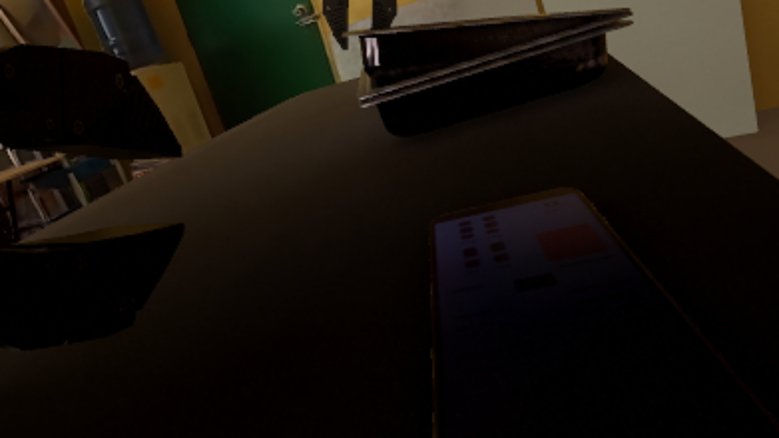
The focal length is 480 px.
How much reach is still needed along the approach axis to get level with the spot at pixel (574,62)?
roughly 258 millimetres
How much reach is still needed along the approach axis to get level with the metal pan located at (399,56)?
roughly 253 millimetres
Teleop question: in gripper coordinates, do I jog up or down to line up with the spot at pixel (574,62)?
up
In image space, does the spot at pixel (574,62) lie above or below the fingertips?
above
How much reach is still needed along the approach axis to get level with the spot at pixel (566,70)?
roughly 261 millimetres
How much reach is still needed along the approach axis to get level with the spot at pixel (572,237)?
roughly 9 millimetres
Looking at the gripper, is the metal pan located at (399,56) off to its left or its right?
right
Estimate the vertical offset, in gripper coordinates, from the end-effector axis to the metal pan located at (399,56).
up by 122 millimetres
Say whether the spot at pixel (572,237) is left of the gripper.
no
